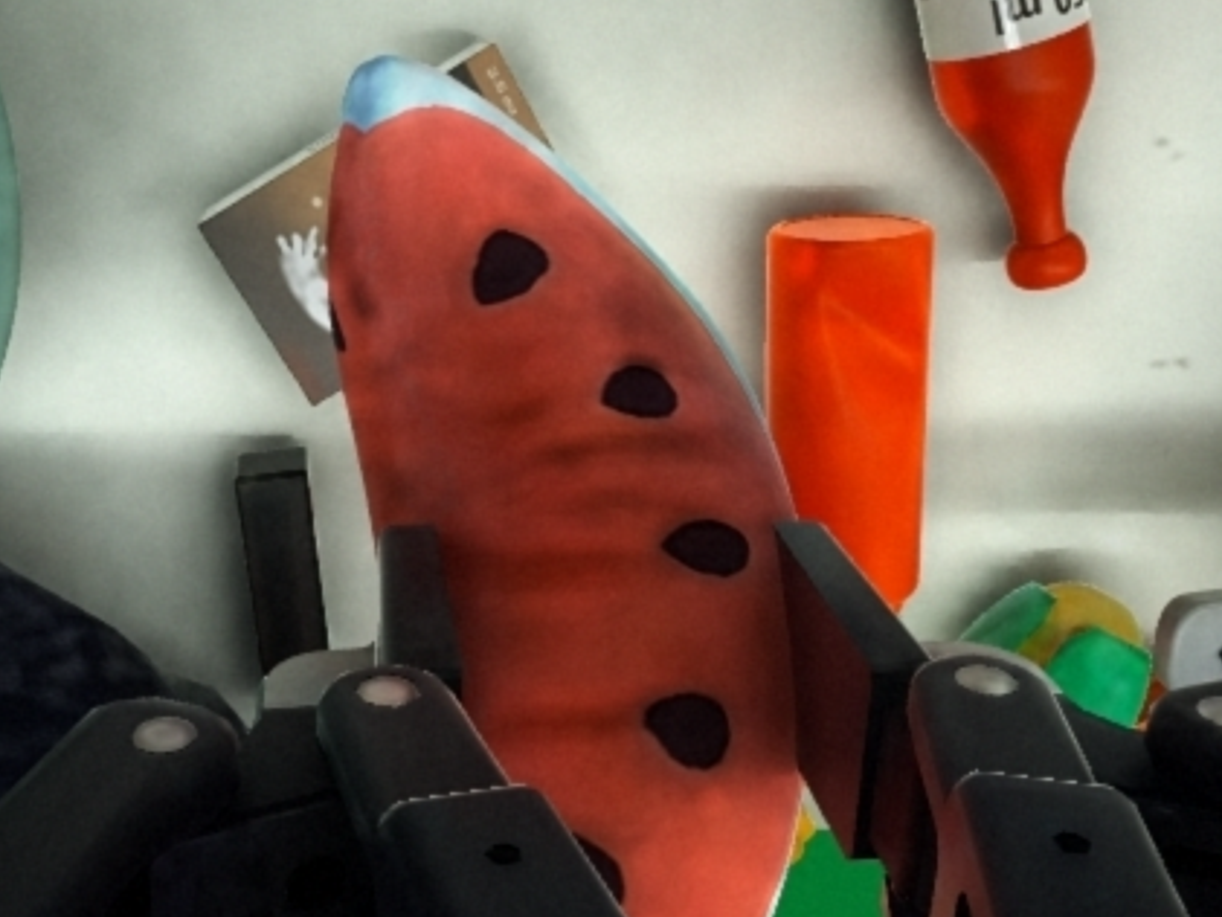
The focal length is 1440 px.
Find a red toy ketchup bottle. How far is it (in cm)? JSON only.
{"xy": [999, 21], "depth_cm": 29.8}
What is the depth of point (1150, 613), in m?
0.380
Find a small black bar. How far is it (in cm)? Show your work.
Pixel: (294, 578)
Edges: (246, 566), (318, 557)
Size in pixels = √((318 - 246)² + (566 - 557)²) = 73 px
Real size ≈ 1.7 cm
Distance from the camera = focal length · real size / size in pixels = 1440 · 1.7 / 73 = 33.5 cm
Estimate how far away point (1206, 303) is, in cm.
35.4
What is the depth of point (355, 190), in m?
0.181
